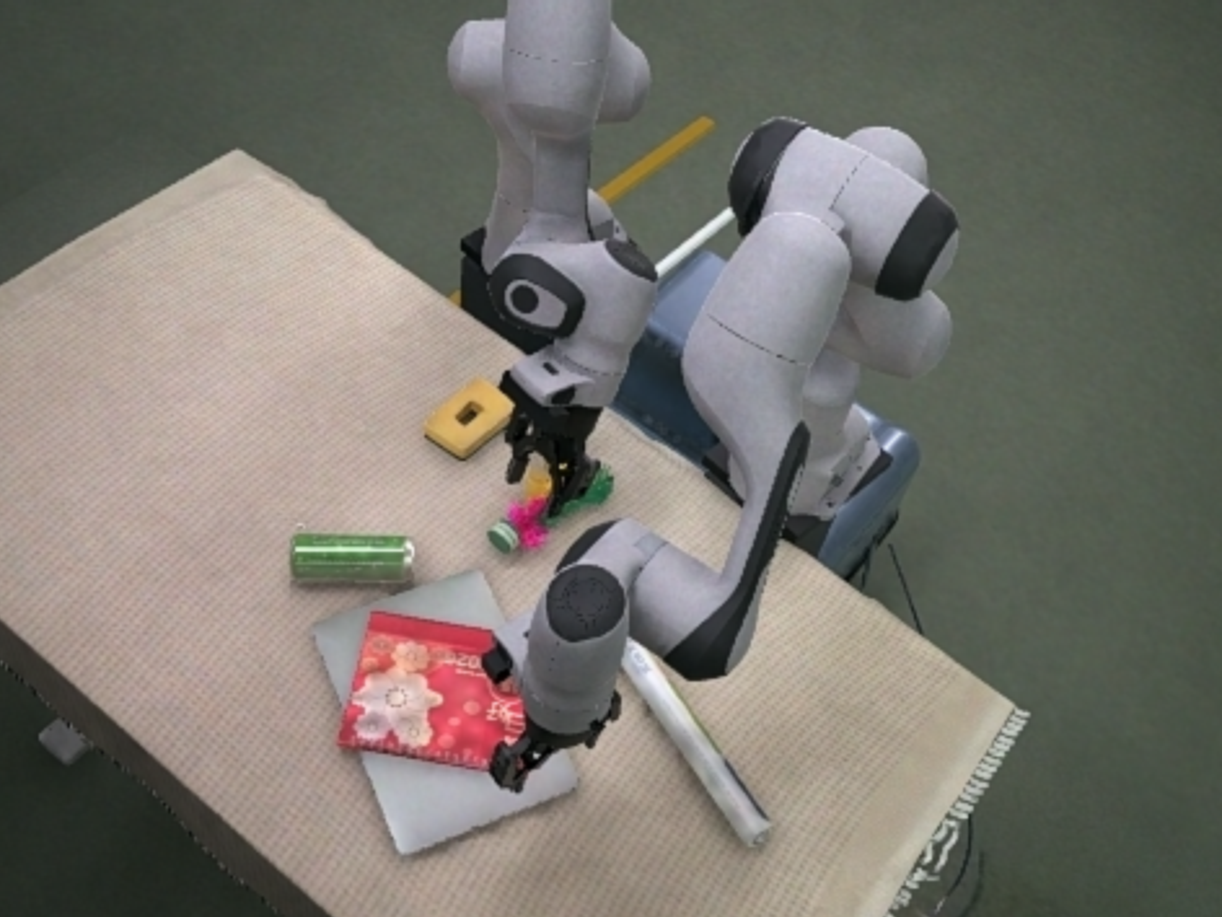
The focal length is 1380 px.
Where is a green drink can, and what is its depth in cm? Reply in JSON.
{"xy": [304, 555], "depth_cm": 162.3}
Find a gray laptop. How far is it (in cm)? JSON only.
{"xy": [418, 822], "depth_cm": 149.4}
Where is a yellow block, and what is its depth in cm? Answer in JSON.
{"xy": [449, 433], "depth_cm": 179.1}
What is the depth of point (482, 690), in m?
1.58
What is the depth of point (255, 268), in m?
1.95
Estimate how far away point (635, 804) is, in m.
1.56
